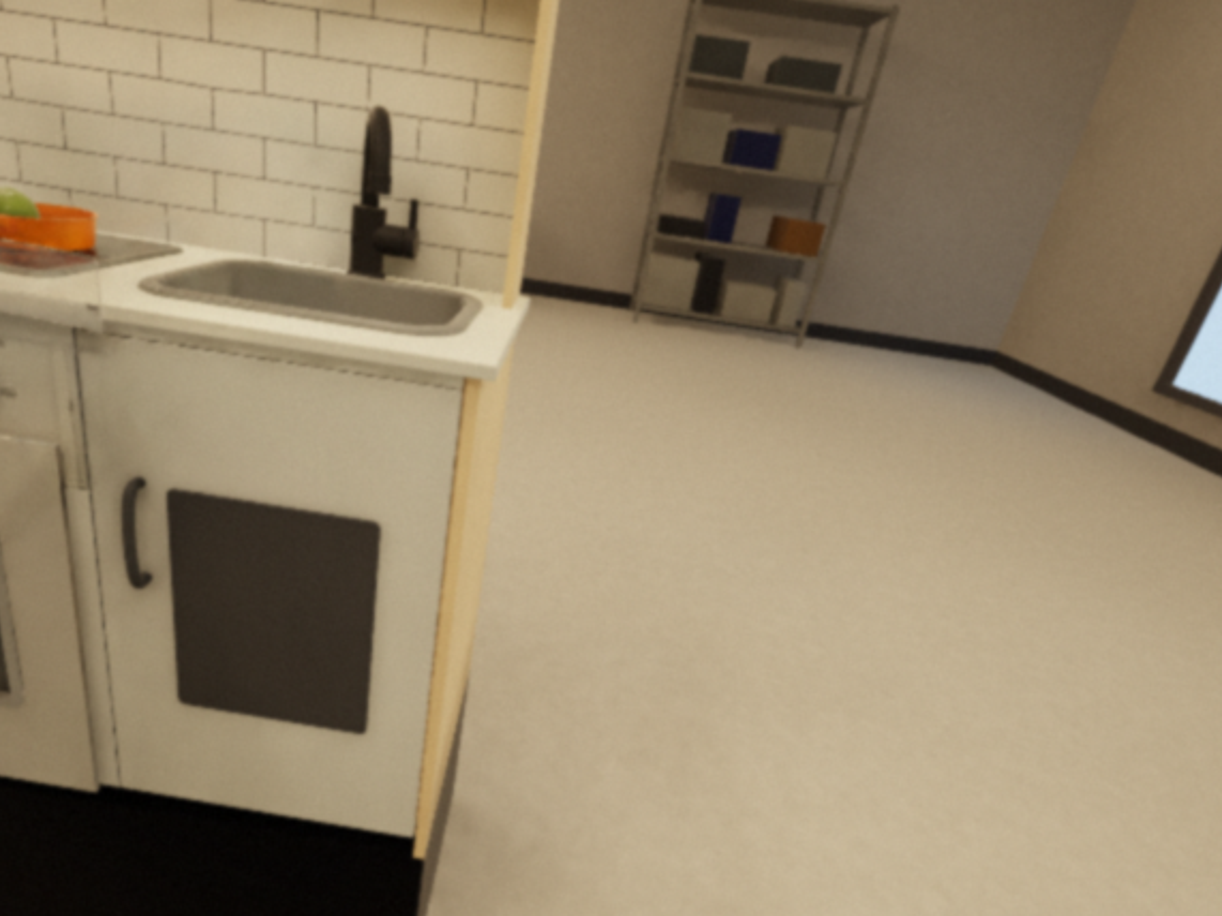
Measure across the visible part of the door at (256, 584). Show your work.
True span: about 26.5 cm
Endpoints: (98, 567), (440, 605)
Apparent span = sqrt((440 - 98)^2 + (605 - 567)^2) = 344 px
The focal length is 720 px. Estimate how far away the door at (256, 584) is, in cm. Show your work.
Depth = focal length * true span / apparent span = 720 * 26.5 / 344 = 55.5 cm
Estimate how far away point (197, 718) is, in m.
0.599
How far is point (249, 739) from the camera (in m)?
0.604
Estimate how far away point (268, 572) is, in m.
0.537
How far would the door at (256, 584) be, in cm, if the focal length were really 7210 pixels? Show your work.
Depth = focal length * true span / apparent span = 7210 * 26.5 / 344 = 555.4 cm
